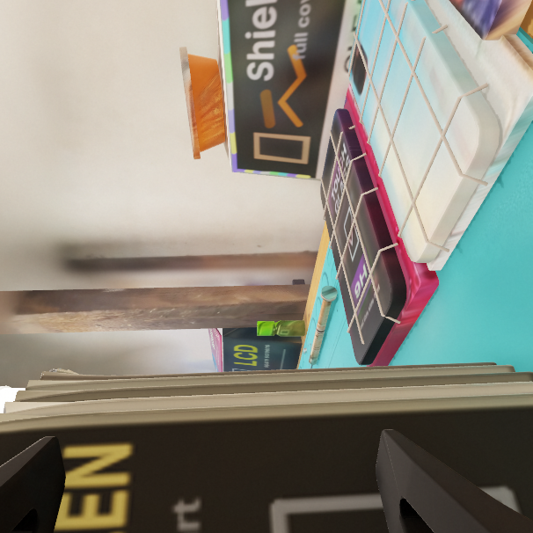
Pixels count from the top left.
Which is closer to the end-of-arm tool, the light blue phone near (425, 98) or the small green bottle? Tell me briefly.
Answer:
Closest is the light blue phone.
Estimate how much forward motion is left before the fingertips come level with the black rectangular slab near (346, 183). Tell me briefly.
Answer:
208 mm ahead.
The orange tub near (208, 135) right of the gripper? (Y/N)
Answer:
N
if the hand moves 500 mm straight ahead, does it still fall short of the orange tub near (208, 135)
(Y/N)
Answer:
N
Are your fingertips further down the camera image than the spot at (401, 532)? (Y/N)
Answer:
N.
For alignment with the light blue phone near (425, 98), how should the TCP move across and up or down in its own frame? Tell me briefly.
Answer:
Move 85 mm right and 76 mm up.
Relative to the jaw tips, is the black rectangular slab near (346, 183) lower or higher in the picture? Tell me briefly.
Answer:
The black rectangular slab near (346, 183) is higher in the picture.
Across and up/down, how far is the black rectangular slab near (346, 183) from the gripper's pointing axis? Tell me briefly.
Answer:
Shift 79 mm right and 23 mm up.
